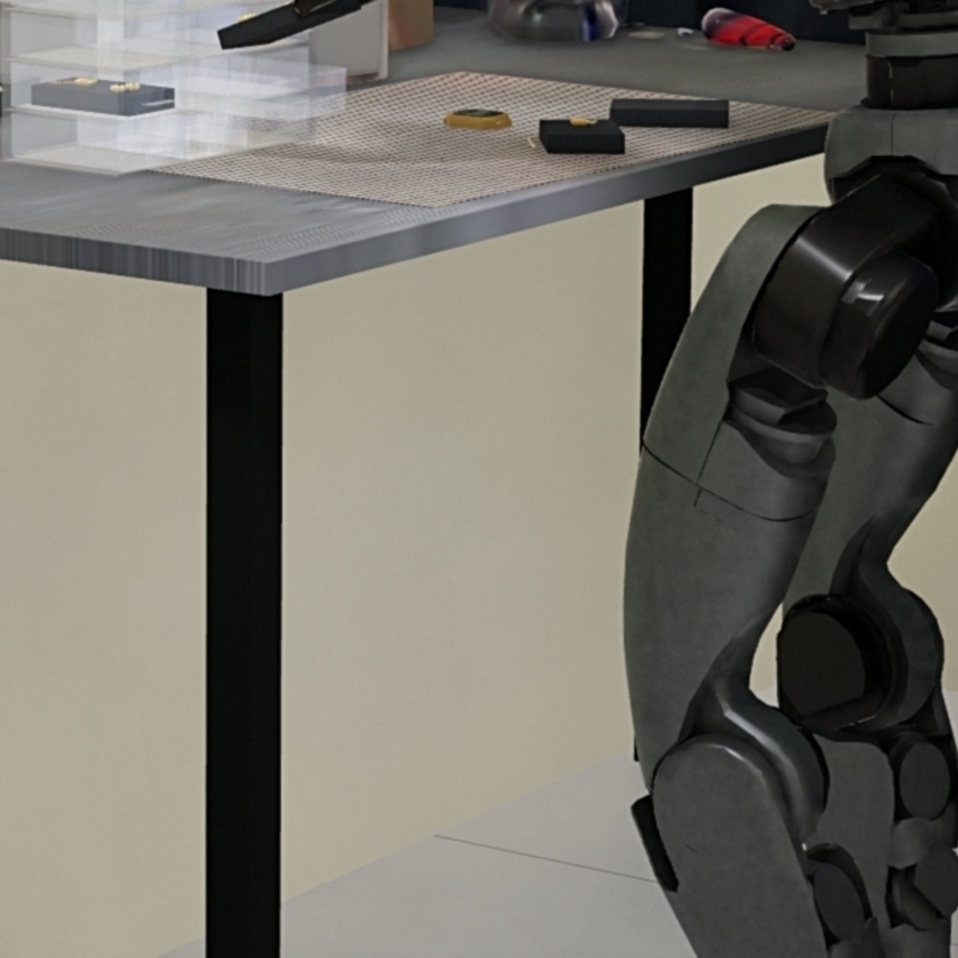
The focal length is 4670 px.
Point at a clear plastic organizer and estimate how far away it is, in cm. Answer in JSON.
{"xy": [77, 81], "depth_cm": 273.0}
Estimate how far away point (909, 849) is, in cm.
296.0
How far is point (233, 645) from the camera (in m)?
2.563
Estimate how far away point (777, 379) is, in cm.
270.4
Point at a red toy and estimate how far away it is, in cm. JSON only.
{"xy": [718, 28], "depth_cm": 331.2}
